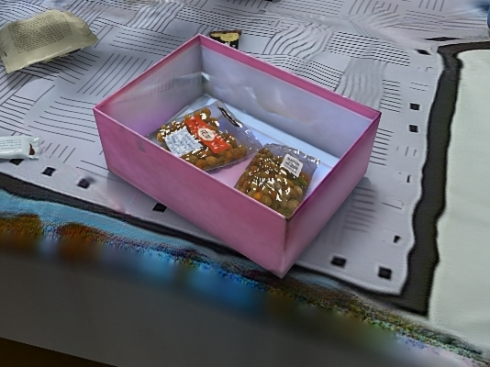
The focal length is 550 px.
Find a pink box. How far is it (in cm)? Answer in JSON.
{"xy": [202, 202], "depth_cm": 63.2}
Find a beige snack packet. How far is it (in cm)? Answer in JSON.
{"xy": [46, 44], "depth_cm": 91.8}
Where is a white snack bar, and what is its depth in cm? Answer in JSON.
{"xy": [7, 150], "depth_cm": 76.2}
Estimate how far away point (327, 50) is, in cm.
96.2
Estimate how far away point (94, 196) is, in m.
0.71
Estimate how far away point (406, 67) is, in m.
0.92
